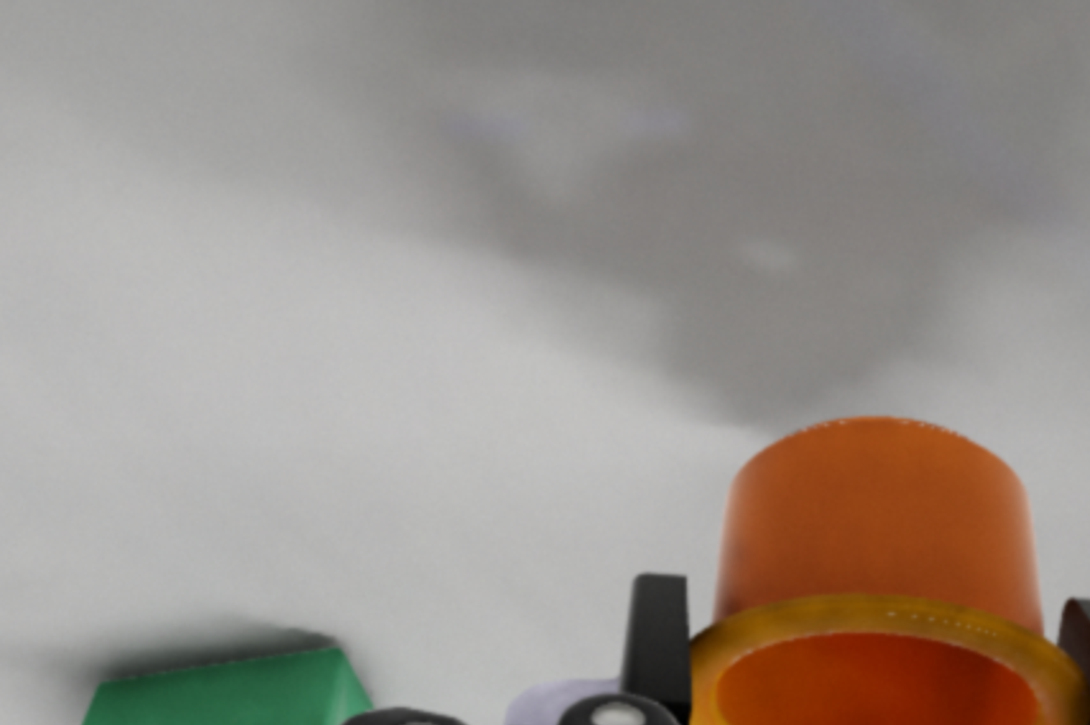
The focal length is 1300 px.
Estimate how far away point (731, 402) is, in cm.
21.8
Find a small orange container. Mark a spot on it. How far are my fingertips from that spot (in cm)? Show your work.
Where the fingertips would meet: at (862, 645), depth ~ 17.0 cm
Small orange container: at (927, 596), depth ~ 14.6 cm
Forward = object depth - fingertip depth = 14.6 - 17.0 = -2.4 cm
Right of the fingertips ~ 0.3 cm
Down from the fingertips ~ -0.9 cm
Straight-line distance = sqrt(forward**2 + right**2 + down**2) = sqrt((-2.4)**2 + 0.3**2 + (-0.9)**2) = 2.6 cm
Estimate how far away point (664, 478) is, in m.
0.23
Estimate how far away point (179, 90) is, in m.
0.18
